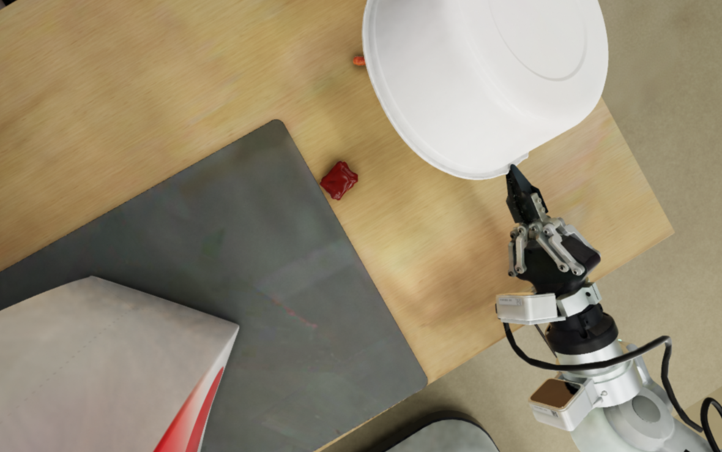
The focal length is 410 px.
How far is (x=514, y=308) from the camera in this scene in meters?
0.391

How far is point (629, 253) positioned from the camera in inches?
21.75

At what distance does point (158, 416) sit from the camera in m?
0.305

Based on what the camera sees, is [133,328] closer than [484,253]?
Yes

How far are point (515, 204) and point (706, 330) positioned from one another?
55.06 inches

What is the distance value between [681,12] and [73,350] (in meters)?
1.746

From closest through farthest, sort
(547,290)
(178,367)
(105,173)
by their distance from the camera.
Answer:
(178,367) < (547,290) < (105,173)

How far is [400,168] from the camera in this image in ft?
1.730

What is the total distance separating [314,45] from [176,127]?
0.661ft

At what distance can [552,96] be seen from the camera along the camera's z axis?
32.4 centimetres

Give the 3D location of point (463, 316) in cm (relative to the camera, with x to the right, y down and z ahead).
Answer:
(13.6, 11.9, 54.4)

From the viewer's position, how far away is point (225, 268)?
51.9cm

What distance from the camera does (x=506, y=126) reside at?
1.061ft

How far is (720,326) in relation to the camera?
53.51 inches

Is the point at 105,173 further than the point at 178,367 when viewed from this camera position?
Yes

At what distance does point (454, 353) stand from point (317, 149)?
32.2 centimetres

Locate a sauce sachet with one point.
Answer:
(338, 177)

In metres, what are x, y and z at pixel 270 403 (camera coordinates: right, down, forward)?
(-0.118, 0.231, 0.533)
